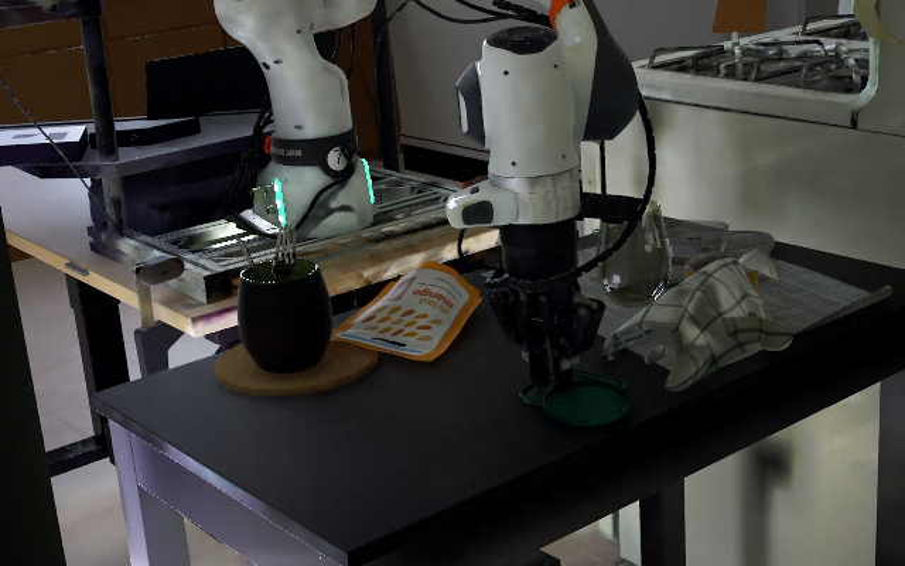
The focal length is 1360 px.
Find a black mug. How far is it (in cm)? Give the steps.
Position in the image: (301, 330)
Edge pixels: (237, 319), (332, 314)
Apparent span = √((332 - 237)² + (319 - 314)²) = 95 px
Physical span ≈ 10.3 cm
Distance = focal length · physical span / apparent span = 1360 · 10.3 / 95 = 147.5 cm
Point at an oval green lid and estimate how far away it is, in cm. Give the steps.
Position in the image: (600, 405)
Edge pixels: (543, 403), (629, 403)
Apparent span = 629 - 543 = 86 px
Physical span ≈ 8.6 cm
Distance = focal length · physical span / apparent span = 1360 · 8.6 / 86 = 136.0 cm
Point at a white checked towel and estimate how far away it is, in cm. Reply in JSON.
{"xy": [706, 306], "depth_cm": 143.7}
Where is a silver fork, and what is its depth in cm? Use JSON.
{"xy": [279, 273], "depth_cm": 144.7}
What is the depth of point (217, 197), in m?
2.08
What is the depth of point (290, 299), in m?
1.46
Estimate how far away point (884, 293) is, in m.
1.57
